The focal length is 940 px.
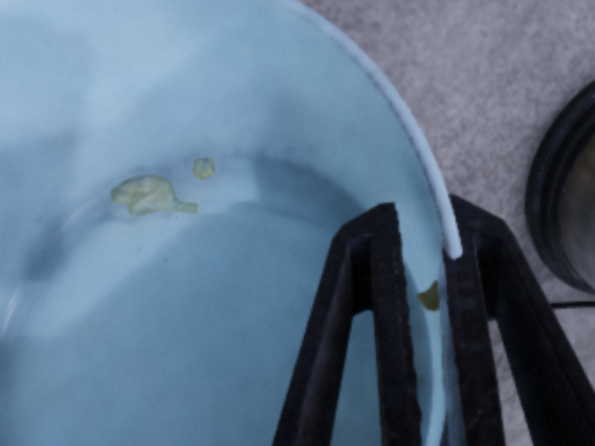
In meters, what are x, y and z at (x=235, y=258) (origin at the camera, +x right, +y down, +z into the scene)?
(-0.011, 0.006, 0.172)

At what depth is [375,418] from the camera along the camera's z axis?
0.15m

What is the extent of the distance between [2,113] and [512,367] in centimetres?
10.1

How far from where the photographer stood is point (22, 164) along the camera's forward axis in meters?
0.17

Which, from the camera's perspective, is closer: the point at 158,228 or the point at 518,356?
the point at 518,356

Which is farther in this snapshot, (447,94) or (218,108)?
(447,94)

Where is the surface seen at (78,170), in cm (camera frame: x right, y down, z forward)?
(-4.1, -1.0, 18.0)

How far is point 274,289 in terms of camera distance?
0.17 metres

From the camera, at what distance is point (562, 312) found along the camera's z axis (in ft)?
2.78

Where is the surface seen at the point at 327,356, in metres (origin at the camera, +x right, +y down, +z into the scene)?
(0.003, 0.015, 0.103)

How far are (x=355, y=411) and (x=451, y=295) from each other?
0.06m

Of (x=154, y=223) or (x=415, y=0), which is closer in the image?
(x=154, y=223)

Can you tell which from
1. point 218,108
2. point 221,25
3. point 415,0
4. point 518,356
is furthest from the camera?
point 415,0

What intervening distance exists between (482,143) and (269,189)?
0.60m

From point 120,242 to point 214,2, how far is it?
0.195ft

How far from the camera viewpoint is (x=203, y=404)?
0.545ft

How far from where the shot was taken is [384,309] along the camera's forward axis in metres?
0.10

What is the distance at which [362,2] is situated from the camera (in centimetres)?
67.2

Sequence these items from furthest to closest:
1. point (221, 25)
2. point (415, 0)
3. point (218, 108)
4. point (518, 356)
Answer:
point (415, 0)
point (218, 108)
point (221, 25)
point (518, 356)

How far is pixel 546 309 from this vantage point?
100 millimetres

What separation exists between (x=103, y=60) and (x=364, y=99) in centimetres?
5.4

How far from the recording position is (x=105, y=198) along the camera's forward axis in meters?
0.19

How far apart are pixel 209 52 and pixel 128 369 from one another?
6.1 cm
